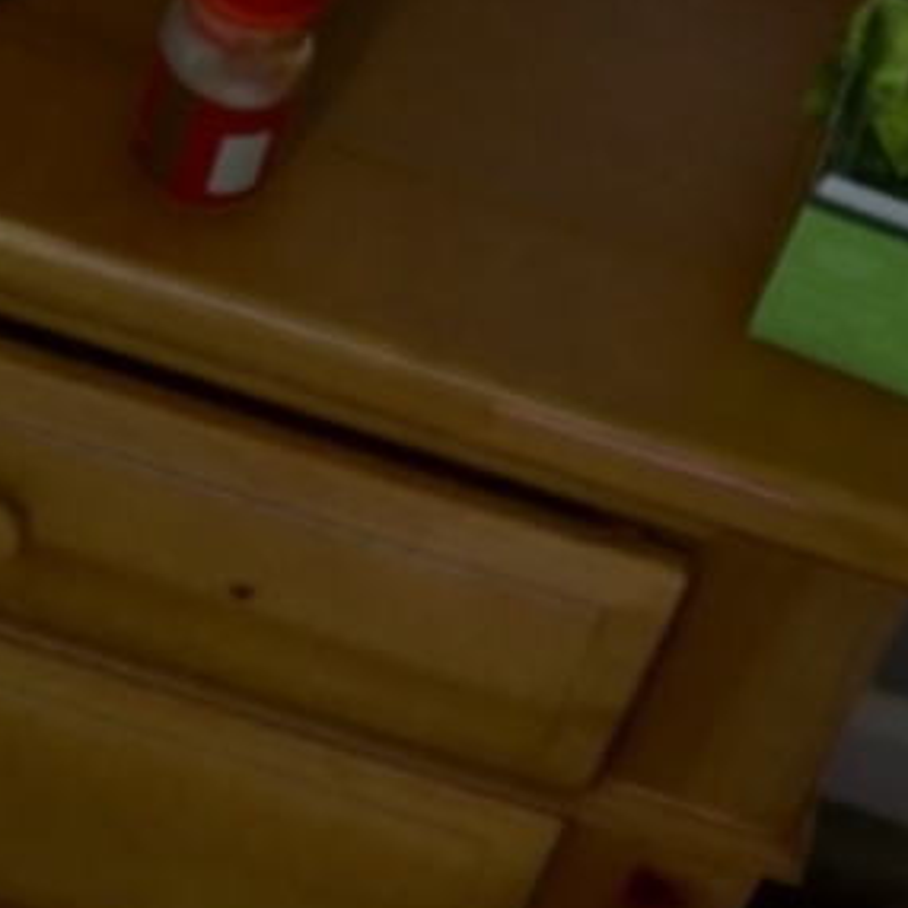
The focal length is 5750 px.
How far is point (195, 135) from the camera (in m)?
2.044
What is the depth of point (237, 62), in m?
2.015
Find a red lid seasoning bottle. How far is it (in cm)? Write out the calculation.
Position in the image: (189, 100)
Edge pixels: (146, 82), (289, 126)
Size in the image = sqrt((289 - 146)^2 + (126 - 82)^2) = 150 px
Real size: about 5.3 cm
Depth = focal length * real size / size in the image = 5750 * 5.3 / 150 = 203.2 cm
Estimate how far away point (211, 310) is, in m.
2.063
